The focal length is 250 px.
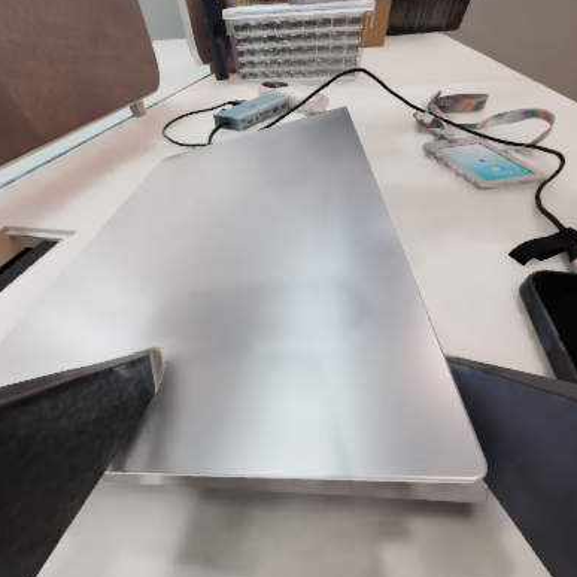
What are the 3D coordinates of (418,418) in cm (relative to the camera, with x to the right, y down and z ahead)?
(3.2, 3.3, 5.8)

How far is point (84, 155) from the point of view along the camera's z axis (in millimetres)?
369

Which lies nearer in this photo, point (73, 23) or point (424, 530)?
point (424, 530)

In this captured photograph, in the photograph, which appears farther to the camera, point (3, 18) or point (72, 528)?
point (3, 18)

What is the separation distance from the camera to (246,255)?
4.95 inches

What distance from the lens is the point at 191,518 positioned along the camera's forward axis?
0.080 meters

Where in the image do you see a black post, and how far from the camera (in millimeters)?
(218, 64), 691 millimeters

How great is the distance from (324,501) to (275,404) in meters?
0.053

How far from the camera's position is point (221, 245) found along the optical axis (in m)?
0.138

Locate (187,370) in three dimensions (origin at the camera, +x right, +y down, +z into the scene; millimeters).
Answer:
(-36, 30, 84)

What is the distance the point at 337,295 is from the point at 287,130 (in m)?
0.214

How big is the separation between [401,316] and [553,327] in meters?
0.105

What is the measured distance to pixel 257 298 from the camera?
10.2cm

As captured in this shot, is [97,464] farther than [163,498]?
No

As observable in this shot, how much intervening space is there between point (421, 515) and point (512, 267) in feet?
0.548

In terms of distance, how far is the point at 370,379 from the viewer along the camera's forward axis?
0.068 m

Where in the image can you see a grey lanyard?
(430,121)

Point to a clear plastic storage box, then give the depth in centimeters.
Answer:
[315, 35], 58.6 centimeters

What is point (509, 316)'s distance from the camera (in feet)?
0.478

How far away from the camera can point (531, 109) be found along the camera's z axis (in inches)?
12.30
